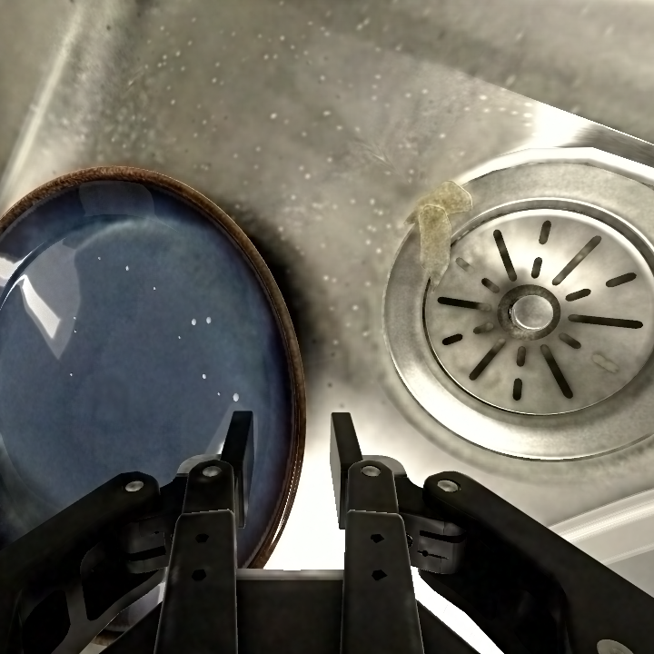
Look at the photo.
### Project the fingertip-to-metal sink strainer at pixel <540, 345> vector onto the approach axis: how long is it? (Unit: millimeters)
30 mm

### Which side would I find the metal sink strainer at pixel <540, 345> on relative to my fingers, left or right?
right

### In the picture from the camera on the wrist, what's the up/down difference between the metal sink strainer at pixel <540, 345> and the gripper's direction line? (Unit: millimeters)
up 26 mm

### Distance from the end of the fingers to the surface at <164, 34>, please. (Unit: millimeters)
213 mm

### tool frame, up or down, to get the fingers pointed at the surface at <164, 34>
up

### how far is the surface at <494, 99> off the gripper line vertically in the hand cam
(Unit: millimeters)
up 124 mm

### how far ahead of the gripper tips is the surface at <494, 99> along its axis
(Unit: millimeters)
38 mm

